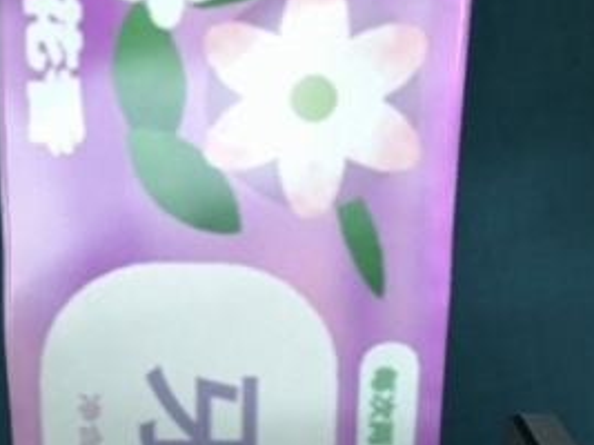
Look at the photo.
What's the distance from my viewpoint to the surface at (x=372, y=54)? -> ~135 mm
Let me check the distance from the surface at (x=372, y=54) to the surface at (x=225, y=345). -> ~39 mm
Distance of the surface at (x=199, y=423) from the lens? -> ~146 mm
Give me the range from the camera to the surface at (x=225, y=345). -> ~143 mm
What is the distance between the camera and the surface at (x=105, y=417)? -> ~145 mm
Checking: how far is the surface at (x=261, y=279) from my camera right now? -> ~141 mm
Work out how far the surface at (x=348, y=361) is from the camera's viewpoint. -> ~145 mm
